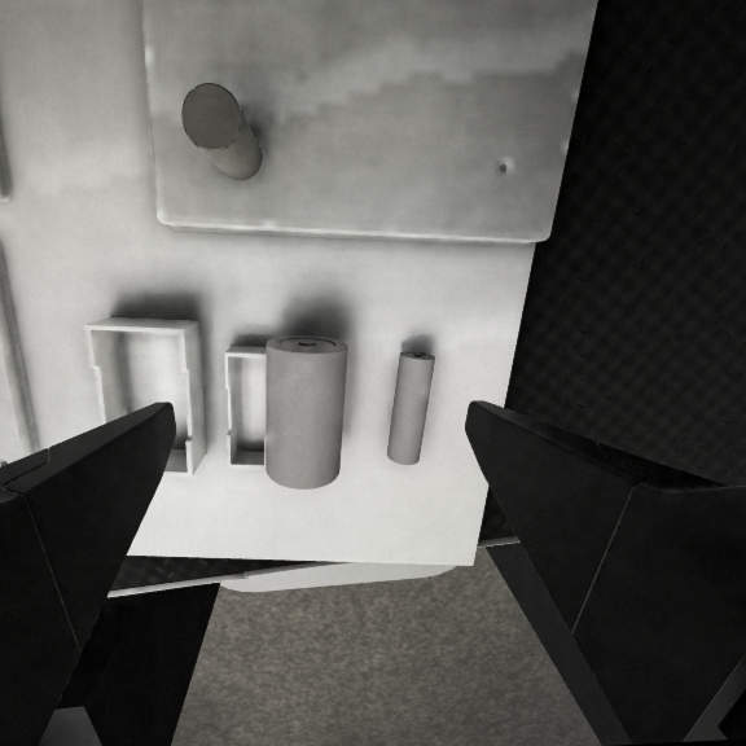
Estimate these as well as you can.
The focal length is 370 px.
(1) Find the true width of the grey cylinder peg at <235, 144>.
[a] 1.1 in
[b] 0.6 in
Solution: b
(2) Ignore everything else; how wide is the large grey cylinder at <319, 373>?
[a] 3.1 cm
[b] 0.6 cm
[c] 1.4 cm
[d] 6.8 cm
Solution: a
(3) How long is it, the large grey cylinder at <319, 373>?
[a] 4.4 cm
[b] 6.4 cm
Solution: b
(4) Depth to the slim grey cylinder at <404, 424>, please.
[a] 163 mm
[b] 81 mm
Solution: a
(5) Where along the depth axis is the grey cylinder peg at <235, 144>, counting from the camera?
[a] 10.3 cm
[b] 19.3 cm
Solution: a
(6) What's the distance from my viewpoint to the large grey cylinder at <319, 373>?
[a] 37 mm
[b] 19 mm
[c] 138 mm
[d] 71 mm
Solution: c
